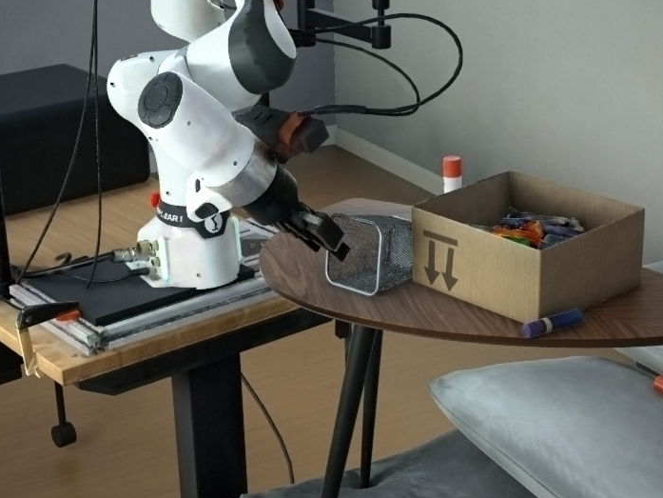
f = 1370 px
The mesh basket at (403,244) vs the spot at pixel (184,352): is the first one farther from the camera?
No.
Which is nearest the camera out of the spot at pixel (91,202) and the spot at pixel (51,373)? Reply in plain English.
Looking at the spot at pixel (91,202) and the spot at pixel (51,373), the camera sits closer to the spot at pixel (51,373).
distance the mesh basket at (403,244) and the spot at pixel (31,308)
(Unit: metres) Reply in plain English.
distance from the mesh basket at (403,244) to the spot at pixel (31,308) is roughly 0.67 m
